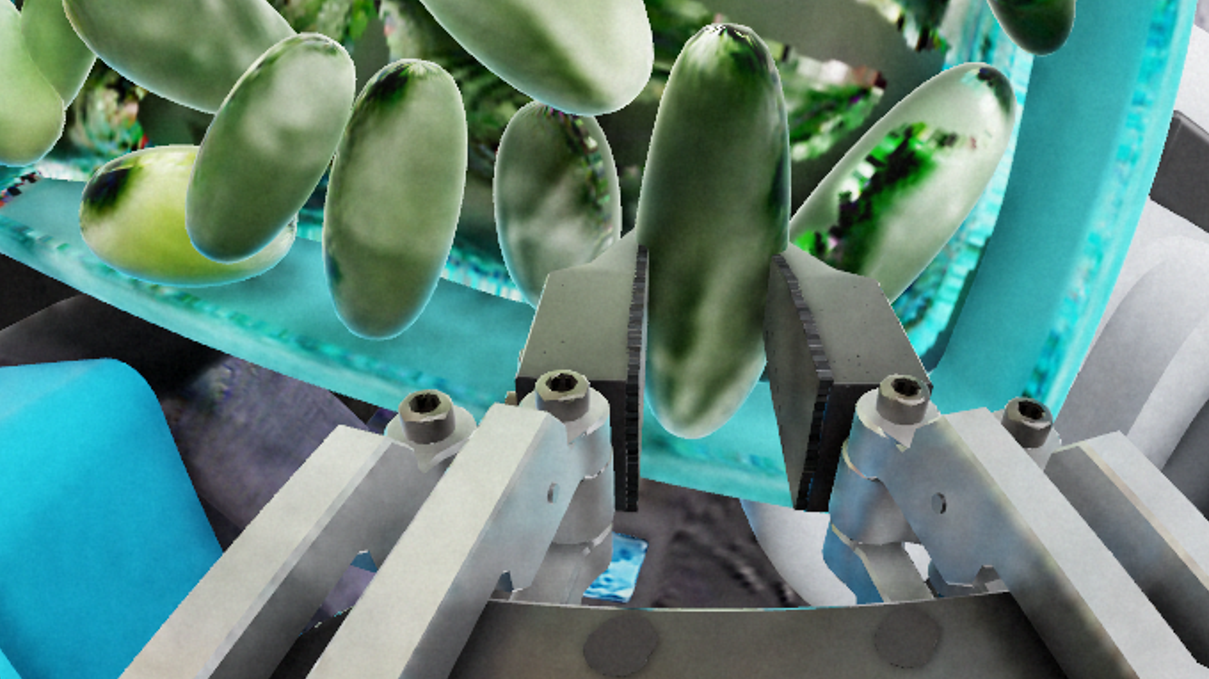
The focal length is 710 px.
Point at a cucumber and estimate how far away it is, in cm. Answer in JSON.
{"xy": [735, 231], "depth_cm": 10.4}
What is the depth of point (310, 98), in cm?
10.6
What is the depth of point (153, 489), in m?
0.156
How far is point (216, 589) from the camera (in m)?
0.037
